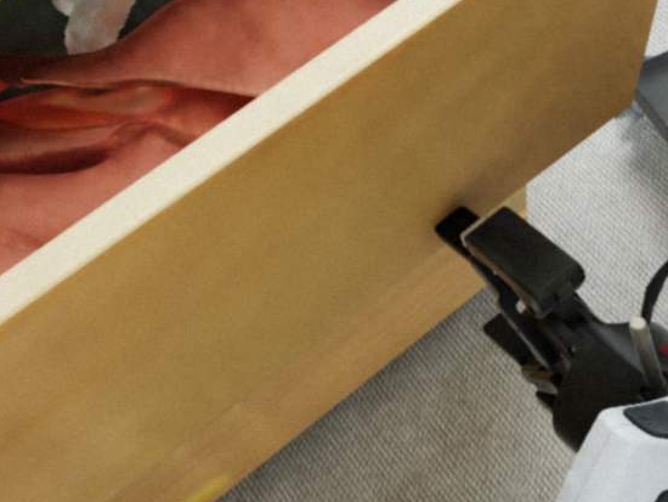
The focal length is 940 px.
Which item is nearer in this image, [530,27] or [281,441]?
[530,27]

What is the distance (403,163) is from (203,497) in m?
0.59

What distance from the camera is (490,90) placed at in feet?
1.44

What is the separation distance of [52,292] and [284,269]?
0.13 m

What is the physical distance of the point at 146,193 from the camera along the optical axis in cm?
35.0

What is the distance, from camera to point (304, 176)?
390mm

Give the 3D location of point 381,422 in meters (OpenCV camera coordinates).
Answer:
(0.052, 0.187, 1.022)

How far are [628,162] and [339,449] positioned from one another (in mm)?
475

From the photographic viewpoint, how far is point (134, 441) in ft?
1.57

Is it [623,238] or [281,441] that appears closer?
[281,441]

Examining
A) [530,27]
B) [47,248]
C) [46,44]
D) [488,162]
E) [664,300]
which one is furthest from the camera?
[664,300]

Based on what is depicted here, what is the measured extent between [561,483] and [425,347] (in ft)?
0.67

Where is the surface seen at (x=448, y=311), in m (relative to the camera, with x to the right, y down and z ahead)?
(0.122, 0.065, 0.992)

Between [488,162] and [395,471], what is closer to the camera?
[488,162]

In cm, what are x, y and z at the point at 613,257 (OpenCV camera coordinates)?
(31.7, 0.7, 105.3)

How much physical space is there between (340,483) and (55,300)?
0.70 m

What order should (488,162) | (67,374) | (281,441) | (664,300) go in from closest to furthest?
(67,374) → (488,162) → (281,441) → (664,300)

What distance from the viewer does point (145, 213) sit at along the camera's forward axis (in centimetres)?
34.6

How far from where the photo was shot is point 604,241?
3.486 ft

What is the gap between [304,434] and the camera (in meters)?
1.03

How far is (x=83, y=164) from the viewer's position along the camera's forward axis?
0.53 metres

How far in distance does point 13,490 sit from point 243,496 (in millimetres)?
601

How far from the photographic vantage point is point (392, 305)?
2.875ft
